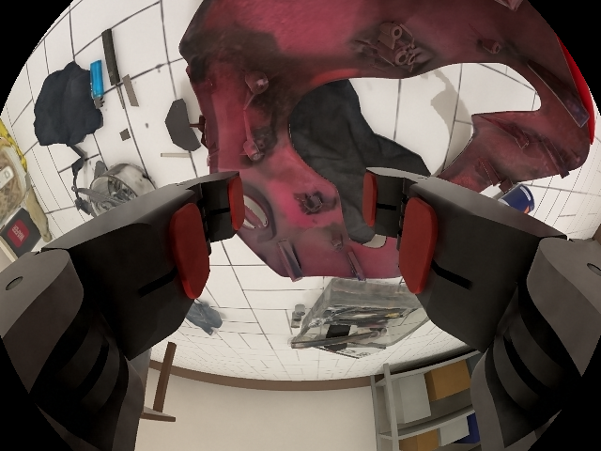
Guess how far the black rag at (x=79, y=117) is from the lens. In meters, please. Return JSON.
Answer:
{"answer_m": 0.193}
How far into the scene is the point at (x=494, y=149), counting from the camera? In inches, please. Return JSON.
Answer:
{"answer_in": 7.5}
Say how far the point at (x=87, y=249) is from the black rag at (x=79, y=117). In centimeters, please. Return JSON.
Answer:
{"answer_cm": 38.5}
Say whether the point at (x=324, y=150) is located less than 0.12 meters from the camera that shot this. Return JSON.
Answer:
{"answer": false}
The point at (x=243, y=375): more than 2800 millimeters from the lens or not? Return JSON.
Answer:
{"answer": false}
